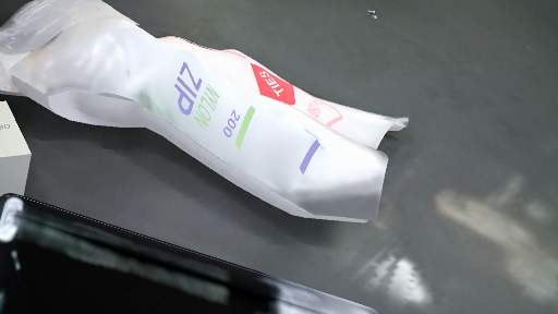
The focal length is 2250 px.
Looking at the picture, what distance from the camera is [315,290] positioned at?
2.040 metres

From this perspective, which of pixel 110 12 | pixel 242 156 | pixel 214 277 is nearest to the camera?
pixel 214 277

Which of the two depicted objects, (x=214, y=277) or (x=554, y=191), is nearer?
(x=214, y=277)

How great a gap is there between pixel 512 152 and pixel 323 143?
0.258m

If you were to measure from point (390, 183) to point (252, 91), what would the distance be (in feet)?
0.570

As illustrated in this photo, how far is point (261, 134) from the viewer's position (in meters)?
2.235

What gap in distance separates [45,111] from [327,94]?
325 millimetres

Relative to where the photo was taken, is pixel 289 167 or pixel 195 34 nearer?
pixel 289 167

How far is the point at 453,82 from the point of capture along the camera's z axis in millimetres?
2501

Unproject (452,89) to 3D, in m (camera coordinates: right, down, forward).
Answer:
(0.192, -0.074, 2.487)

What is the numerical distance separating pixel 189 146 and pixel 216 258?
0.638ft

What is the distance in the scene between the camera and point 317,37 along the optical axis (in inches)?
99.10

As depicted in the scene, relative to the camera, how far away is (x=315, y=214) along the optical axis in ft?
7.050

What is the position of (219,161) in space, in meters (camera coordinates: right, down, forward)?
(-0.058, 0.005, 2.188)

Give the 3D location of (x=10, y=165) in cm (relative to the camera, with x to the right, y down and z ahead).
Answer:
(-25.3, 0.8, 211.8)

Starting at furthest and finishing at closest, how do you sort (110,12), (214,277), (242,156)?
(110,12), (242,156), (214,277)

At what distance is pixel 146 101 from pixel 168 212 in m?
0.118

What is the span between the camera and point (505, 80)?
2530 millimetres

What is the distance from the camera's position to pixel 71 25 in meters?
2.302

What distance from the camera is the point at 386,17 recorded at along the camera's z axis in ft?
8.490

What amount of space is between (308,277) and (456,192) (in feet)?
0.811

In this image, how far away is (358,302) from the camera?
212.6cm

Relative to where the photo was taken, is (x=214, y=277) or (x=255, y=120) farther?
(x=255, y=120)
